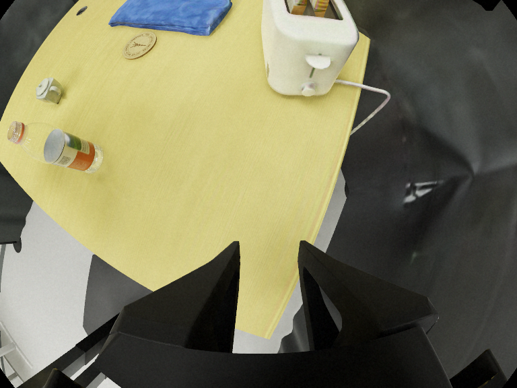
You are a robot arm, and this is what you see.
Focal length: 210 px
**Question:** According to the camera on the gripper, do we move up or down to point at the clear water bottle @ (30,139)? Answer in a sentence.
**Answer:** In the gripper's camera frame, the direction toward the clear water bottle @ (30,139) is up.

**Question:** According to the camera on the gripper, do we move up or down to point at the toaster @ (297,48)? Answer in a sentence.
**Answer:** In the gripper's camera frame, the direction toward the toaster @ (297,48) is up.

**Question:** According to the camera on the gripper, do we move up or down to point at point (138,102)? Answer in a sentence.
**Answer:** In the gripper's camera frame, the direction toward point (138,102) is up.

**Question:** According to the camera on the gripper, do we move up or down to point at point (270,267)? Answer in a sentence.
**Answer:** In the gripper's camera frame, the direction toward point (270,267) is down.

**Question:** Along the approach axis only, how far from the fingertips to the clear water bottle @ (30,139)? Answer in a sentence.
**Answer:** Along the gripper's pointing direction, the clear water bottle @ (30,139) lies ahead of the fingertips by 0.095 meters.

